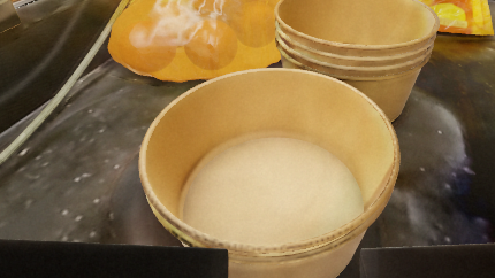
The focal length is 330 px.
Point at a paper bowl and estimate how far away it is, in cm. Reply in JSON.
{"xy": [229, 170], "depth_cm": 24.0}
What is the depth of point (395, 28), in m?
0.34
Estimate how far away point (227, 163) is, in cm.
24.6
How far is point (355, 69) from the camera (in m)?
0.24
